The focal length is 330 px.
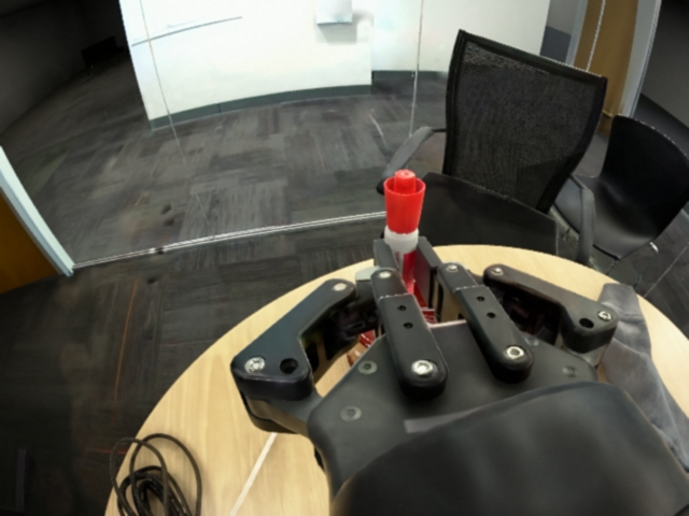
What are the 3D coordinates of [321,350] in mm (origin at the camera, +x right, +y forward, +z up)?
(-8, 111, -33)

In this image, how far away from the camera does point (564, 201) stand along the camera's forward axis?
101.4 centimetres

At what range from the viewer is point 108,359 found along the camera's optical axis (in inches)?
42.81

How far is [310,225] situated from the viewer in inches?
61.37

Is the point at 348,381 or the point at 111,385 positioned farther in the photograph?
the point at 111,385

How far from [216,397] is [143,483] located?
133 millimetres

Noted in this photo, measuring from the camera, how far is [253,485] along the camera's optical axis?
25.9 centimetres

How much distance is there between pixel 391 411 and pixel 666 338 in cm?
57.3

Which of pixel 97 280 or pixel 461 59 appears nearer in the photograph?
pixel 461 59

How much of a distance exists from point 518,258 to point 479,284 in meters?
0.39

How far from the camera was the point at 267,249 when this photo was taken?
4.893ft

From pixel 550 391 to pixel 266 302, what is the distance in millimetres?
1315

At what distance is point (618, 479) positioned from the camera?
0.077 ft

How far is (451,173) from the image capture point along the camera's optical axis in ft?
3.46

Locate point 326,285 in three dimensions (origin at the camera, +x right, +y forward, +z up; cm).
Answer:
(-0.7, 12.3, -1.0)

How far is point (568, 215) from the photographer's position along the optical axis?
0.96 m

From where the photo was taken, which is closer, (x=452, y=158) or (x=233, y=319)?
(x=452, y=158)
